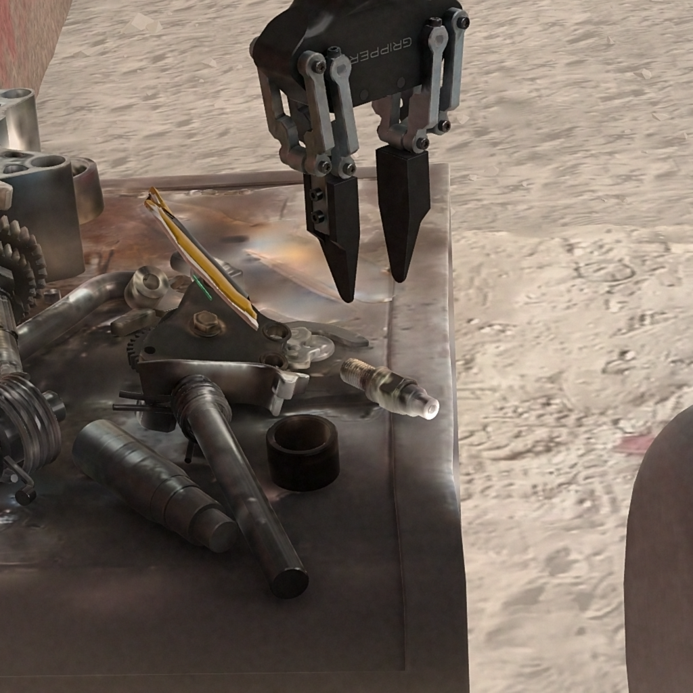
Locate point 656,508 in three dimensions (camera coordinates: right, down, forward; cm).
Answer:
(6.9, 3.6, 40.5)

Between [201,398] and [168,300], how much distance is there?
14.8 cm

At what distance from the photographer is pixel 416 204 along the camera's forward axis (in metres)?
0.773

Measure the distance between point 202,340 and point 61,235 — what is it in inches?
6.00

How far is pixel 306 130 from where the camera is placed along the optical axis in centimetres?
74.3

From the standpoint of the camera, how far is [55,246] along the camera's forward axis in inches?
37.04

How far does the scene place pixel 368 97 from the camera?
733 millimetres

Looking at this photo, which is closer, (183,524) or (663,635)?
(663,635)

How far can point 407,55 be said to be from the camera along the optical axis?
29.13 inches

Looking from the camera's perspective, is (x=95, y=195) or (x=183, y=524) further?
(x=95, y=195)

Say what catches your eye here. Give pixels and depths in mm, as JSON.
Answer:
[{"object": "spark plug", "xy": [385, 383], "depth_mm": 796}, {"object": "long steel bar", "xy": [100, 291], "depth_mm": 906}, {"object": "dark sleeve", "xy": [309, 455], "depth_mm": 742}, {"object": "stepped metal cylinder", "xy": [164, 500], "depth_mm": 717}]

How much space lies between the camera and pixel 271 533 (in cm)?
69.6

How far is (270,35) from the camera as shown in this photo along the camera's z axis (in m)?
0.713

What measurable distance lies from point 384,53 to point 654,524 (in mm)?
363

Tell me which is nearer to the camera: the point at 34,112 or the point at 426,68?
the point at 426,68

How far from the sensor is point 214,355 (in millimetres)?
817

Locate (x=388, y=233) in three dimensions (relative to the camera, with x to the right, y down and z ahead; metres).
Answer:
(0.018, -0.049, 0.788)

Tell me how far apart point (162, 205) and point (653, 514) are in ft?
1.138
